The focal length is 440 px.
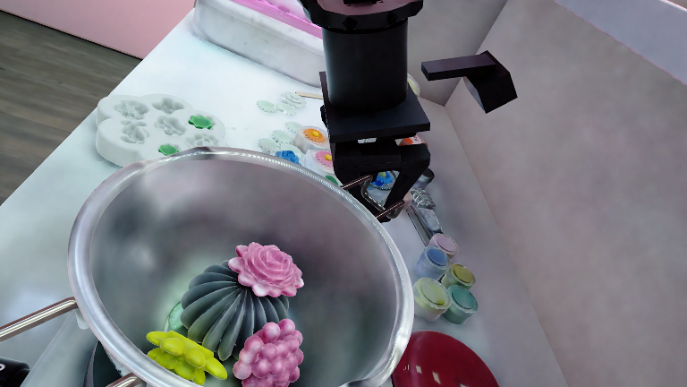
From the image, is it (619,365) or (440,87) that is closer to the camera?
(619,365)

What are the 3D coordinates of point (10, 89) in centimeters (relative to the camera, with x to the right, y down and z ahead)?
(-119.3, -37.3, 157.0)

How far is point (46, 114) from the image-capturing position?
5.071 ft

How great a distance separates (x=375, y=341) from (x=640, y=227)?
0.30 m

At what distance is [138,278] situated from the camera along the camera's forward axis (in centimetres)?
21.2

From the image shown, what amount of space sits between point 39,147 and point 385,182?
4.589ft

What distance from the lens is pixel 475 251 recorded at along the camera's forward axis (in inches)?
19.85

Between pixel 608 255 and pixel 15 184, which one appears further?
pixel 15 184

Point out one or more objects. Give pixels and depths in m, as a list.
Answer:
- pink wax flower [279, 270]: 0.210 m
- white silicone succulent mold [127, 130]: 0.397 m
- white oval box [298, 69]: 0.654 m
- pink wax berry succulent [257, 367]: 0.190 m

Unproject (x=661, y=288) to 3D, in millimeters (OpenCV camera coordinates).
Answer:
(249, 74, 343)

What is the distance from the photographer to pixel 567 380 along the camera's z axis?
1.307ft

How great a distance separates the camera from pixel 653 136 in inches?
15.38

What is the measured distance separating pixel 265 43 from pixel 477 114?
351 millimetres

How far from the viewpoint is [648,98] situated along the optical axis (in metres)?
0.41

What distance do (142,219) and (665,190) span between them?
39.5 cm

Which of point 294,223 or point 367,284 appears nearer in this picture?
point 367,284

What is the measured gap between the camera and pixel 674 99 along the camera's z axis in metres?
0.38

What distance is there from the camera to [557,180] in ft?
1.60
